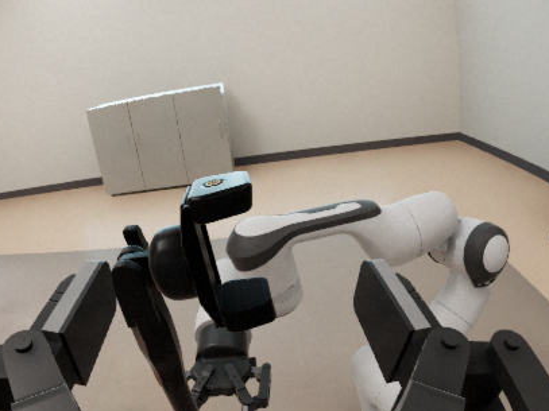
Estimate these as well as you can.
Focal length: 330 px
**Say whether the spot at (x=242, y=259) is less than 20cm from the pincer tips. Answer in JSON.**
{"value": false}

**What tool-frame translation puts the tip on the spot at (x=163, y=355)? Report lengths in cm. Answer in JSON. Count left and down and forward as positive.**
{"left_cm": 4, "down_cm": 9, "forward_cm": 4}

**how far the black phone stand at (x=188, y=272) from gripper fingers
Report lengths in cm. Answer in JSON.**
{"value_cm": 4}

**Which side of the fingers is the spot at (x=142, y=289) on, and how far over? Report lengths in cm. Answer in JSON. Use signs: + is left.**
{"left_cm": 5}

